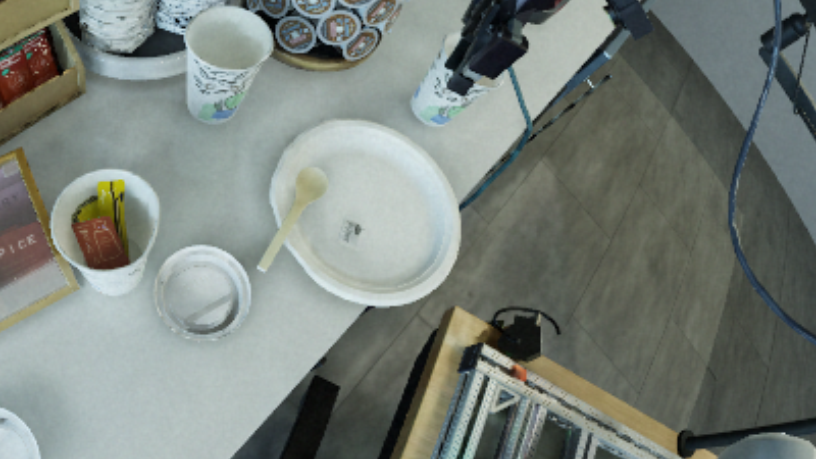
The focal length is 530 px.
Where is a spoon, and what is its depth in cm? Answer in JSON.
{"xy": [313, 180], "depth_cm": 57.2}
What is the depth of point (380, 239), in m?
0.587
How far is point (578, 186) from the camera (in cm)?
208.4
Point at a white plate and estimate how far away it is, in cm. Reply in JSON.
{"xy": [368, 164], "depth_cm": 61.2}
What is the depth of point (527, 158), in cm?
200.2
